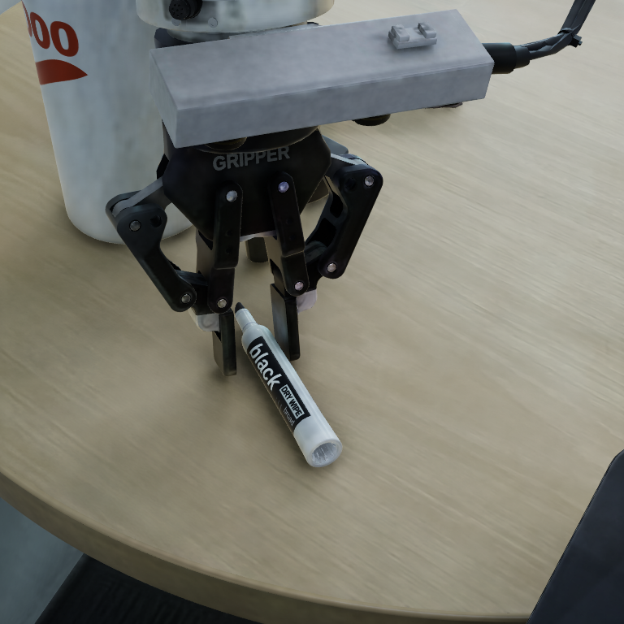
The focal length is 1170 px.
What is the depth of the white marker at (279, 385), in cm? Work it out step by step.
True size ≈ 1.7 cm
Edge pixels: (268, 392), (298, 375)
Size in the image = √((298 − 268)² + (392 − 375)²) = 34 px
Depth = focal length × true size ÷ size in the image = 1170 × 1.7 ÷ 34 = 58.5 cm
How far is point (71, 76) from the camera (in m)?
0.62
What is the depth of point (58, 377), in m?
0.61
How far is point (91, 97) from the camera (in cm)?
62.2
